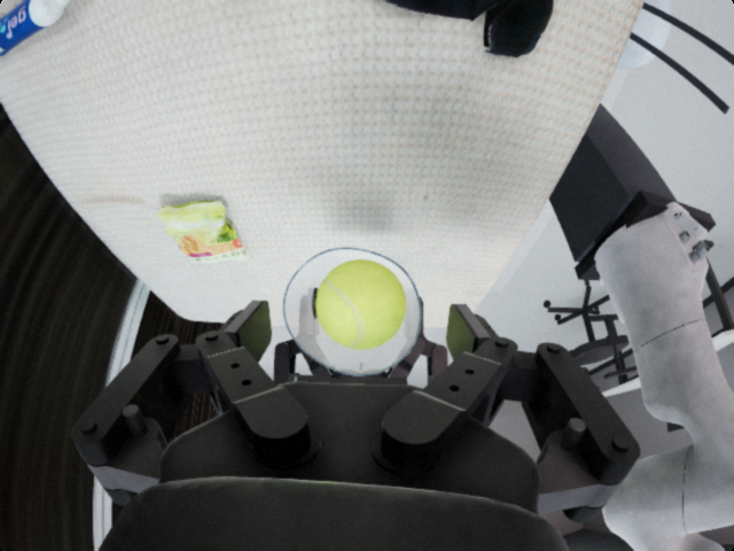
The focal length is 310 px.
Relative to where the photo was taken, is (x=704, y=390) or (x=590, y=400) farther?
(x=704, y=390)

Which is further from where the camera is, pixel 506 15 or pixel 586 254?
pixel 586 254

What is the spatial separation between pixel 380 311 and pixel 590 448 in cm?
15.2

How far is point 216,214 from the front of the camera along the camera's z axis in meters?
0.303

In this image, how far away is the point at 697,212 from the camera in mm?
260

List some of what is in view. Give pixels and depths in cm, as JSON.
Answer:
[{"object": "green snack bag", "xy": [190, 230], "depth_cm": 30.9}]

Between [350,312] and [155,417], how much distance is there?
135 mm

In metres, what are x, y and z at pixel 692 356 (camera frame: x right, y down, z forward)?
(0.343, 0.085, 0.196)

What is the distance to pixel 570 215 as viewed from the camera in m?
0.401

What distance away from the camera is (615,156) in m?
0.319

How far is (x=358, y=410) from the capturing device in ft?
0.232

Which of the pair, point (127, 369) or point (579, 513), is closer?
point (579, 513)

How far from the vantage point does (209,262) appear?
393mm

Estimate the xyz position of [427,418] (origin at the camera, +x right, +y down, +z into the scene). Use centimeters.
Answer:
(1.2, 2.8, 5.6)

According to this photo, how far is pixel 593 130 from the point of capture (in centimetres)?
35.2

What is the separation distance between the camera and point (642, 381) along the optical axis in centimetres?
25.5

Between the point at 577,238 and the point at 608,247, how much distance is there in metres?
0.070

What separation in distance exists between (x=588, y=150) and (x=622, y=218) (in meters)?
0.112
